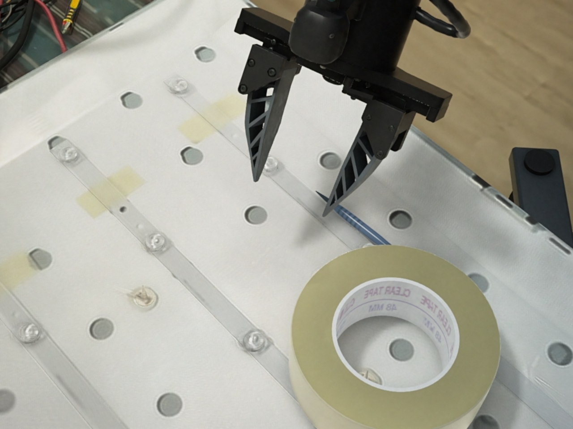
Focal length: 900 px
(1) delta depth the black yellow screwdriver at [71, 9] vs the spot at pixel [493, 370]? Round it.
Solution: Roughly 10 inches.
(2) delta depth the spot at pixel [288, 166] vs the pale yellow tape roll at [354, 281]? Round it.
Solution: Roughly 5 inches.
(3) delta depth the spot at pixel [287, 204] vs the spot at pixel [377, 77]? Round it.
Solution: Roughly 6 inches.
(4) How long would a straight line from the pale yellow tape roll at [354, 281] to the black yellow screwdriver at [71, 9] be? Round it.
Solution: About 16 inches apart.
(5) From the spot at pixel [559, 243], how far is the spot at pixel [287, 204]? Round it.
Solution: ~8 inches
(6) Give me the range from the camera to the spot at pixel [489, 347]. Round it.
Solution: I'd estimate 22 inches.
